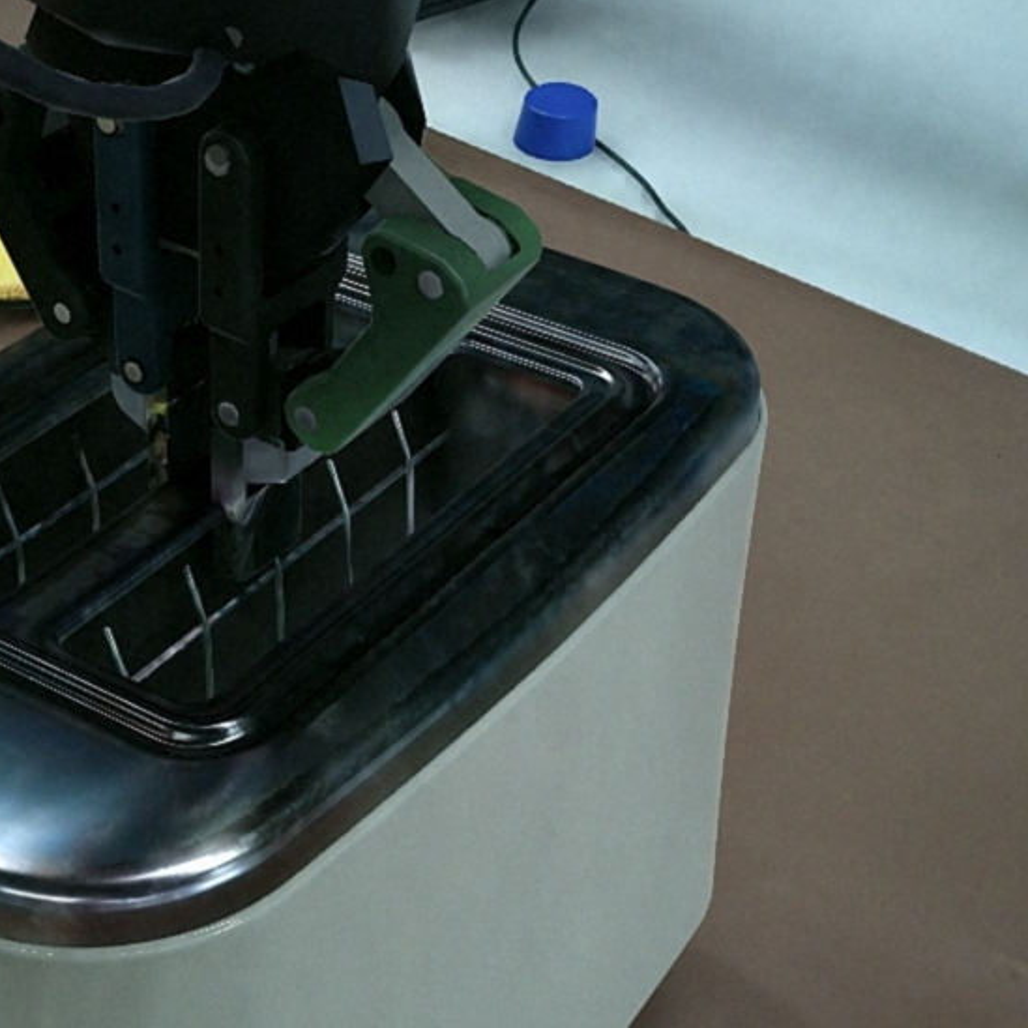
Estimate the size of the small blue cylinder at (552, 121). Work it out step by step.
Actual size ≈ 3.7 cm
Edge pixels: (516, 121), (597, 121)
Apparent size = 597 − 516 = 81 px
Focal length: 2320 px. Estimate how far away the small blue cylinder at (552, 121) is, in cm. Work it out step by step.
Distance from the camera = focal length × actual size ÷ apparent size = 2320 × 3.7 ÷ 81 = 106.0 cm
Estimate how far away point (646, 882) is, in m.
0.549
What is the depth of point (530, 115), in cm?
106.4
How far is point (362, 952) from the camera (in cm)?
43.1
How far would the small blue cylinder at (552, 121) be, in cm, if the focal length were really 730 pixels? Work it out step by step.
Distance from the camera = focal length × actual size ÷ apparent size = 730 × 3.7 ÷ 81 = 33.3 cm
